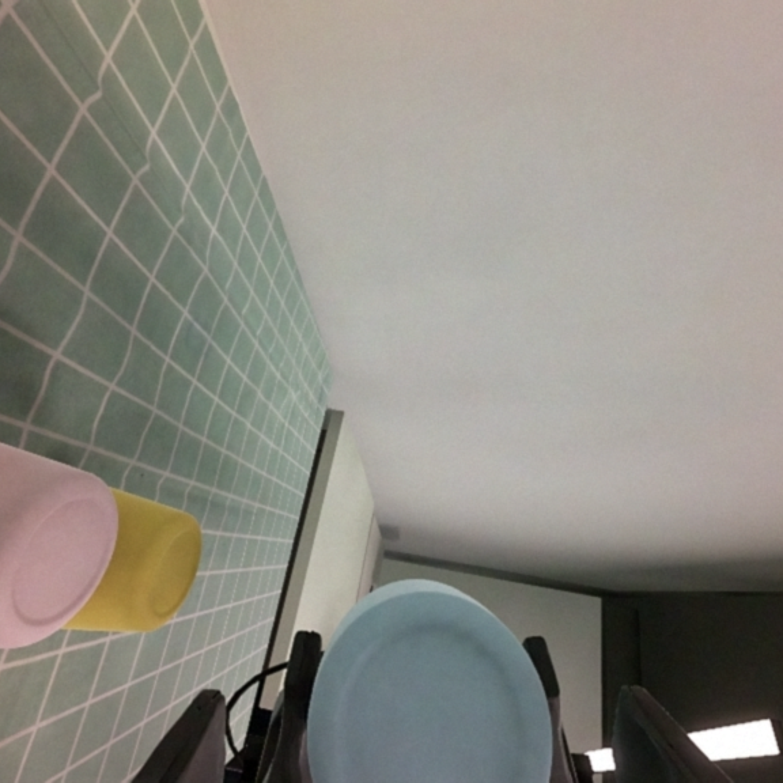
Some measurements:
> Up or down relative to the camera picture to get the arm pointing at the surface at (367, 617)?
Up.
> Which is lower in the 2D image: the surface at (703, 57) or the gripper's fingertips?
The gripper's fingertips.
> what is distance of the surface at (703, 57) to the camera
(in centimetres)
30.8 centimeters.
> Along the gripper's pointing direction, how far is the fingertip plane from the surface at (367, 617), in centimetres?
0.9 centimeters.
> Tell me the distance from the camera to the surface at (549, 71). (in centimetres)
33.2 centimeters.
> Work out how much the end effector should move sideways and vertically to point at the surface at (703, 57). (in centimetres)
19.4 centimeters right, then 23.9 centimeters up.
